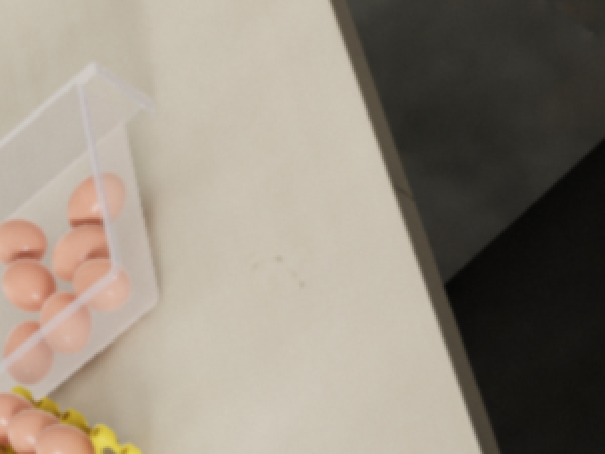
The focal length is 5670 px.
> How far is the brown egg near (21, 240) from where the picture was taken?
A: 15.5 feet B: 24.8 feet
A
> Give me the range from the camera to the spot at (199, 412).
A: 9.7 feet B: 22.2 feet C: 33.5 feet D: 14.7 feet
D
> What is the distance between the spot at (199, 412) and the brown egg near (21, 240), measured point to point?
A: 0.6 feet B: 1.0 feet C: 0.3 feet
B
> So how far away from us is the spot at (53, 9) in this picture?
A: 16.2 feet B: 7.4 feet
A
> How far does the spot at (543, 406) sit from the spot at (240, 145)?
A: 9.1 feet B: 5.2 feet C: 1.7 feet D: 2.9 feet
D
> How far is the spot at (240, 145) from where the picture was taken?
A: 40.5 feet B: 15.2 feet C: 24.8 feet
B
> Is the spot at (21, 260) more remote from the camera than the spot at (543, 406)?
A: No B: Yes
A
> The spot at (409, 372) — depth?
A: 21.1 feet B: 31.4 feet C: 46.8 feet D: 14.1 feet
D
